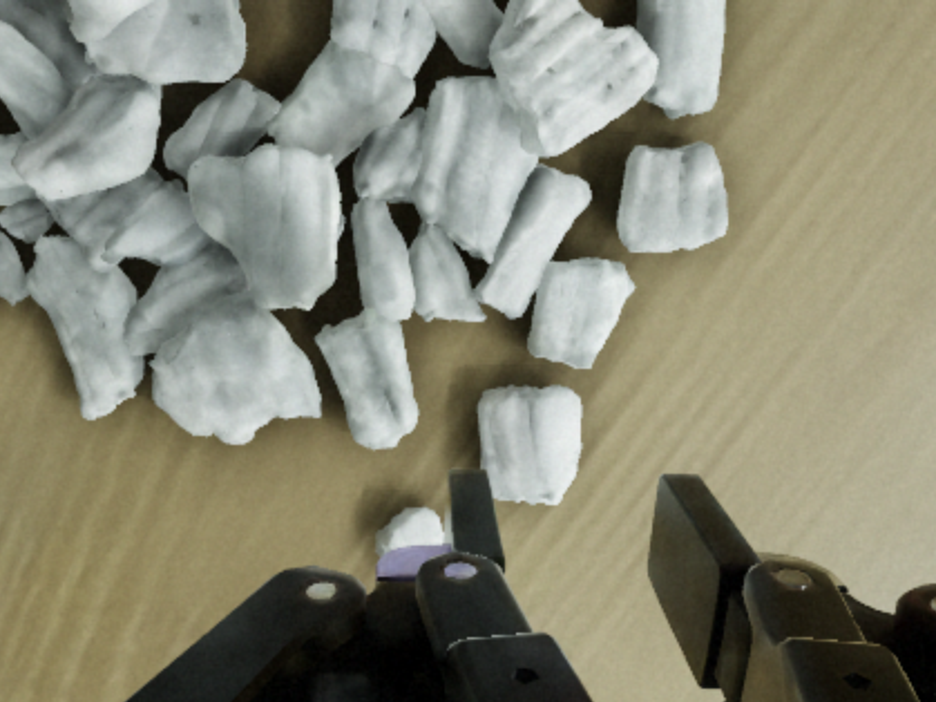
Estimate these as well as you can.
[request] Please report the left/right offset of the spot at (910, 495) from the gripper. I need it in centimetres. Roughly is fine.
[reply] 10 cm to the right.
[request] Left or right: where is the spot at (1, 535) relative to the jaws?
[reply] Left.
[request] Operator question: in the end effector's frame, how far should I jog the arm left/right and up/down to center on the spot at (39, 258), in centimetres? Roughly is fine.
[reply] 11 cm to the left, then 4 cm up.
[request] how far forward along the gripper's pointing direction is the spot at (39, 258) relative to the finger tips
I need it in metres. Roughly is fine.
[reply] Roughly 0.04 m.
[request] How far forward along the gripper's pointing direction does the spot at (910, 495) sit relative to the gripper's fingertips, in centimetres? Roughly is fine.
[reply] Roughly 6 cm.
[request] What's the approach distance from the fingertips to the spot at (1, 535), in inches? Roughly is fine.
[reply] Roughly 2 in.
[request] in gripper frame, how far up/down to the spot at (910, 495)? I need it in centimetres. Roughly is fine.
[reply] 2 cm down.
